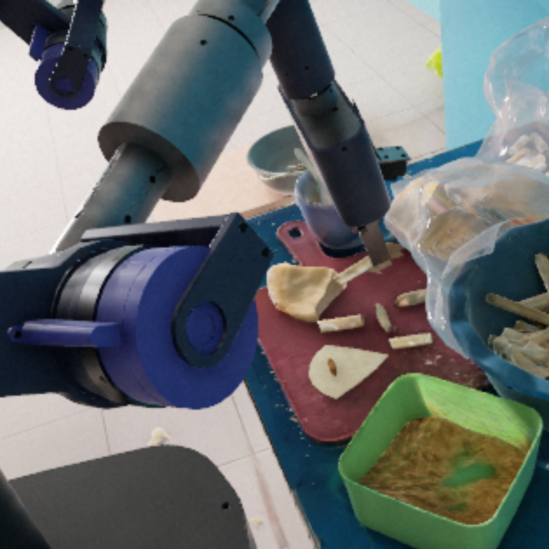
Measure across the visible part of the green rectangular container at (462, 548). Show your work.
True size ≈ 13.0 cm
Opposite edges: (359, 430), (522, 498)
Size in the image = √((522 - 359)² + (498 - 430)²) = 177 px
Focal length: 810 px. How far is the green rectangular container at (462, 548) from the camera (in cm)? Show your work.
Depth = focal length × true size / size in the image = 810 × 13.0 / 177 = 59.5 cm
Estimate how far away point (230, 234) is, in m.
0.372
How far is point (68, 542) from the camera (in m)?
1.146
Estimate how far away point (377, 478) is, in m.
0.654
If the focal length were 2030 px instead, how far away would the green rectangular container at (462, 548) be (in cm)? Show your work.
Depth = focal length × true size / size in the image = 2030 × 13.0 / 177 = 149.1 cm
